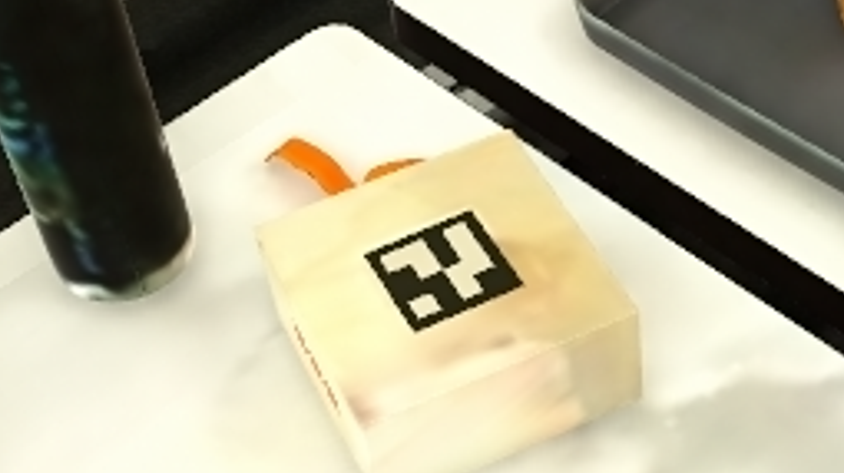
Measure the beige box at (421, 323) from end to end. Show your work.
True span: about 14.0 cm
Edge pixels: (308, 372), (595, 249)
Apparent span = sqrt((595 - 308)^2 + (372 - 249)^2) = 312 px
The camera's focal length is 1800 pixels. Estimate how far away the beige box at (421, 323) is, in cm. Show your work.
Depth = focal length * true span / apparent span = 1800 * 14.0 / 312 = 80.8 cm
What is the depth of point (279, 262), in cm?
80.5
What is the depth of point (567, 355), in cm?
77.2
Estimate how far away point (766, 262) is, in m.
0.872
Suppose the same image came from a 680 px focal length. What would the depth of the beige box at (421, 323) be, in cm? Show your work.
Depth = focal length * true span / apparent span = 680 * 14.0 / 312 = 30.5 cm
